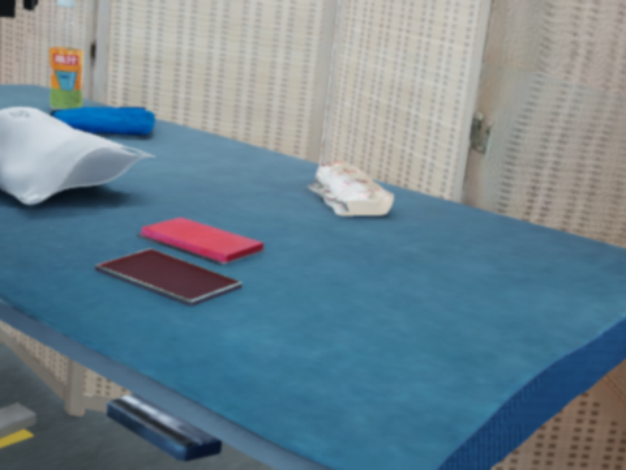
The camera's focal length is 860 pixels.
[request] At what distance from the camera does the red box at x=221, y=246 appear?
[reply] About 0.92 m
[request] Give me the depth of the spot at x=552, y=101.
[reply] About 1.23 m
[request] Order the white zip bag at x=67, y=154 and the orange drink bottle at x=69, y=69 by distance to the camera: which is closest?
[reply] The white zip bag
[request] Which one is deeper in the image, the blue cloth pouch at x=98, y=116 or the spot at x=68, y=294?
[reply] The blue cloth pouch at x=98, y=116
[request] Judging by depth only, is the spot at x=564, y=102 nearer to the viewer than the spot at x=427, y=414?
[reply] No
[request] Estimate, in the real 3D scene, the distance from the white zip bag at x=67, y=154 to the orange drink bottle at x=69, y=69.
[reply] About 0.62 m
